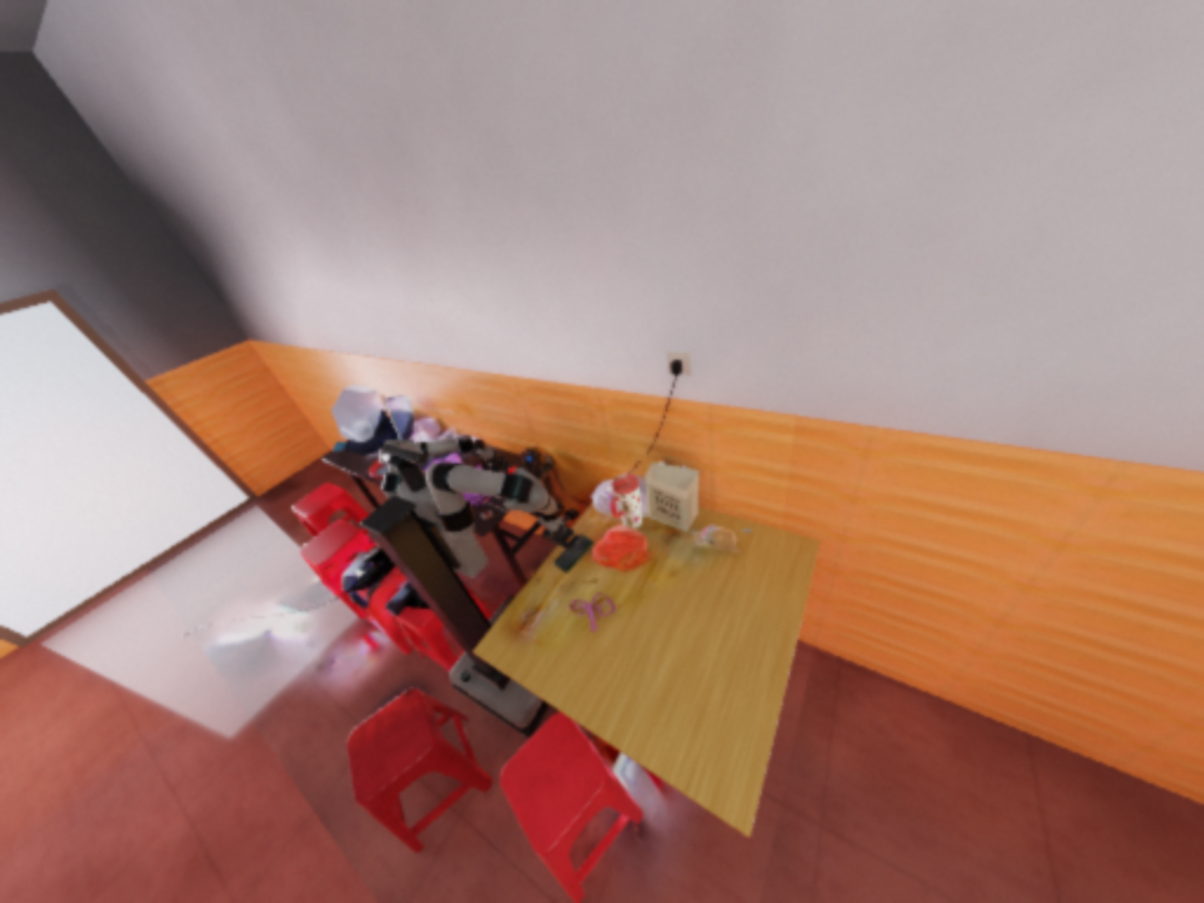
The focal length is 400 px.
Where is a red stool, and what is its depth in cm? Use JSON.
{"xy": [549, 798], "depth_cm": 119.8}
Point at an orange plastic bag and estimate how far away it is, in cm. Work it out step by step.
Location: (619, 551)
Edge pixels: (604, 564), (636, 531)
Size in the image = sqrt((636 - 604)^2 + (564 - 531)^2) = 46 px
True size ≈ 17.5 cm
Depth = focal length * true size / size in the image = 400 * 17.5 / 46 = 152.2 cm
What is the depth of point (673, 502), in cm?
149.3
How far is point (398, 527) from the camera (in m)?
1.188
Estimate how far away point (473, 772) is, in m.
1.545
